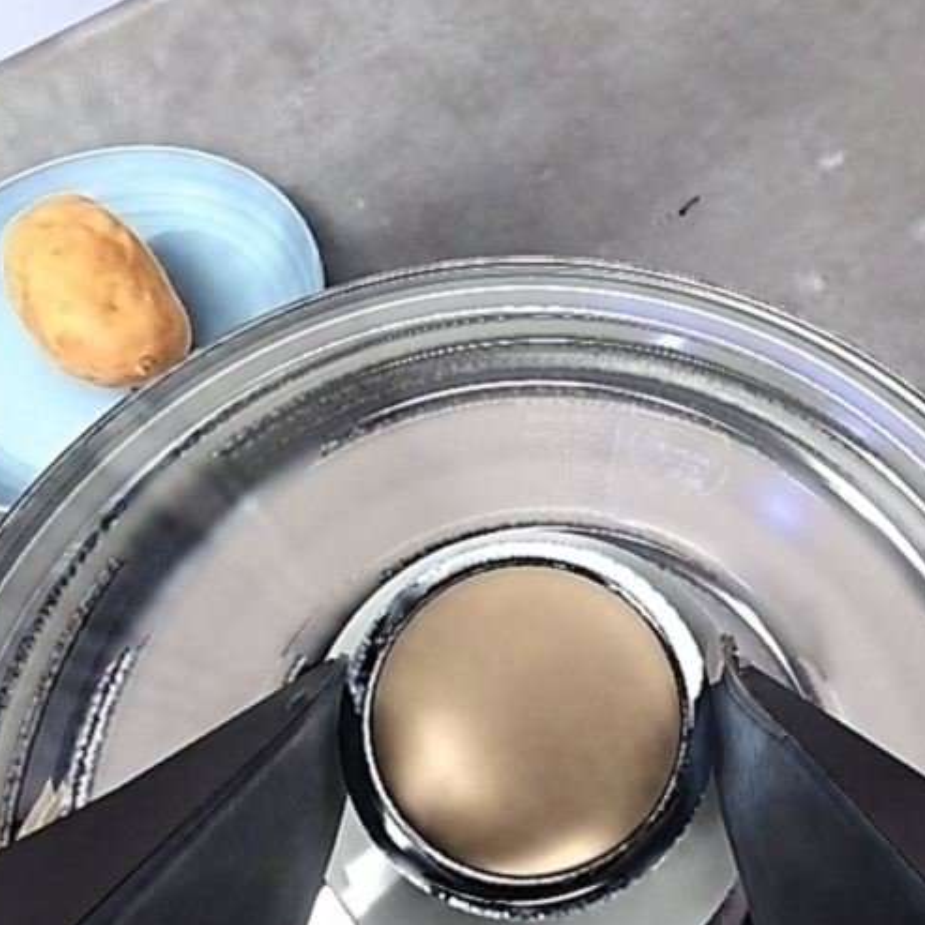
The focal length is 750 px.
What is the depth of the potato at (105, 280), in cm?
30.5
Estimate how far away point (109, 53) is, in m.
0.429
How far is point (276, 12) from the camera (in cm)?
44.0
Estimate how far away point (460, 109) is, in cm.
40.9
